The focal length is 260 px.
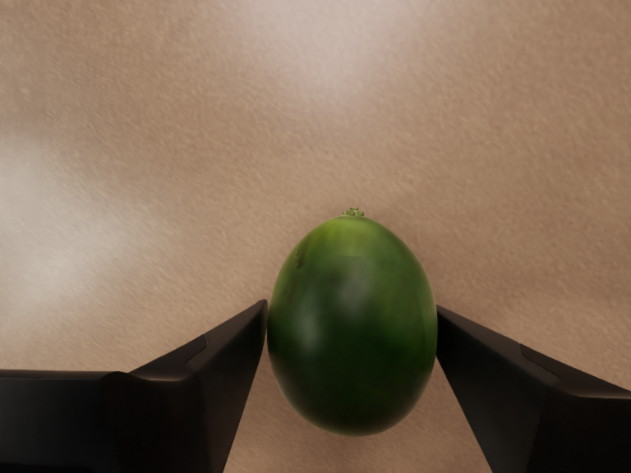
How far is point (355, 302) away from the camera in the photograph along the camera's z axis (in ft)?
0.222

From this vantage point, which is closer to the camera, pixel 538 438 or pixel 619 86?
pixel 538 438

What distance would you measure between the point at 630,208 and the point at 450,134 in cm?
8.4

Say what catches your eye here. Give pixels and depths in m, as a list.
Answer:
- dark green lime [375,374]: 0.068 m

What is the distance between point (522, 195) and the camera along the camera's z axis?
0.113m

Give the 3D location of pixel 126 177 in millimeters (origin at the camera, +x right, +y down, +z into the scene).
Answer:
(-87, -27, 120)

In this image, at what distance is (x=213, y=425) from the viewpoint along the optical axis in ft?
0.198

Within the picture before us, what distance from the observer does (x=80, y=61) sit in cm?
11.0

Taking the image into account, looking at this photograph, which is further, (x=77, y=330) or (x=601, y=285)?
(x=77, y=330)

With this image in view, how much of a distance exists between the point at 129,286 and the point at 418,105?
6.37 inches

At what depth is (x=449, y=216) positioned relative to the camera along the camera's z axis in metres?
0.116

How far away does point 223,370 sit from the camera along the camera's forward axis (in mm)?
65

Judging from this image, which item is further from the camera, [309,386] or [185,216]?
[185,216]

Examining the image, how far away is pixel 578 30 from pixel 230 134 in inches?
5.53

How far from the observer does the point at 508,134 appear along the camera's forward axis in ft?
0.351

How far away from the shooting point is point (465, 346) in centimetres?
7.5

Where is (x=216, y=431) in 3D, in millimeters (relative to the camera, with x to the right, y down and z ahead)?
(-24, 47, 62)

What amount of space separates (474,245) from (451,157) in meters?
0.041
